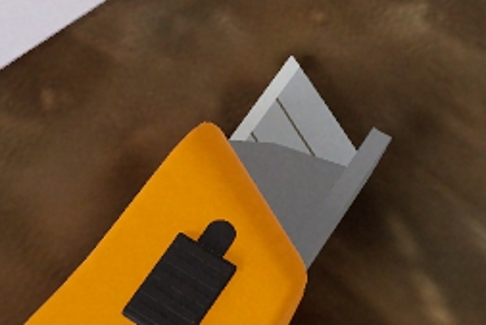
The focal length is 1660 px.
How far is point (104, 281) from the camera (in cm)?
21.2
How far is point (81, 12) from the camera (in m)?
0.248
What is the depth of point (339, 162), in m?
0.234
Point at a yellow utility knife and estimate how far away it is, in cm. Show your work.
Pixel: (196, 237)
Endpoints: (149, 181), (297, 306)
Size in the image = √((297 - 149)² + (306 - 181)²) = 194 px
Physical size ≈ 2.5 cm
Depth = focal length · physical size / size in the image = 1660 · 2.5 / 194 = 21.4 cm
